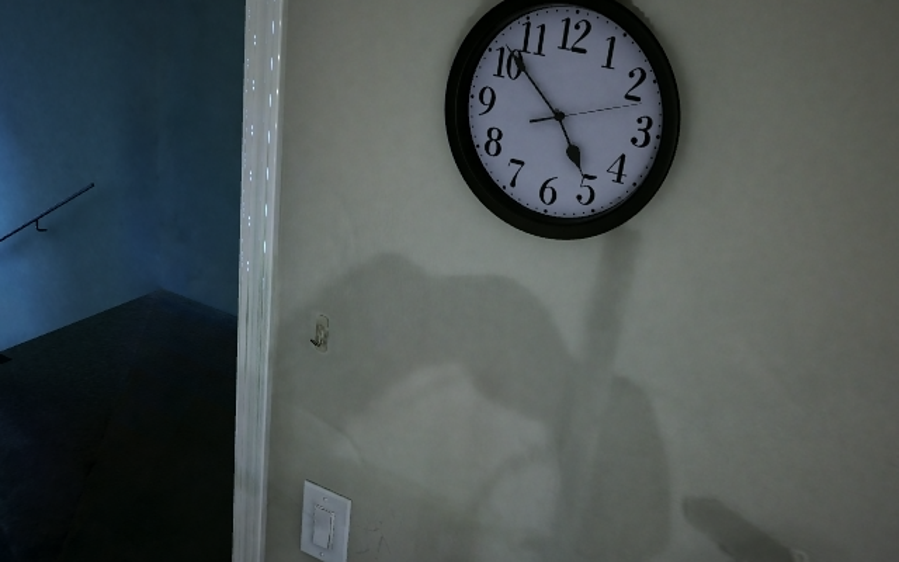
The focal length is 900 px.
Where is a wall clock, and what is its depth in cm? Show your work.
Position in the image: (578, 120)
Edge pixels: (445, 120), (681, 120)
Size in the image = 681 - 445 = 236 px
True size ≈ 24.8 cm
Depth = focal length · true size / size in the image = 900 · 24.8 / 236 = 94.6 cm
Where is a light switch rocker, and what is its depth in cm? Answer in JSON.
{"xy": [320, 516], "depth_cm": 126.1}
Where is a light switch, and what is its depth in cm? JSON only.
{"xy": [337, 509], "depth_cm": 124.3}
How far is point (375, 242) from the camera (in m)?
1.087
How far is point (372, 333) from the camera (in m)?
1.131
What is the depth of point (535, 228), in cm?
93.5
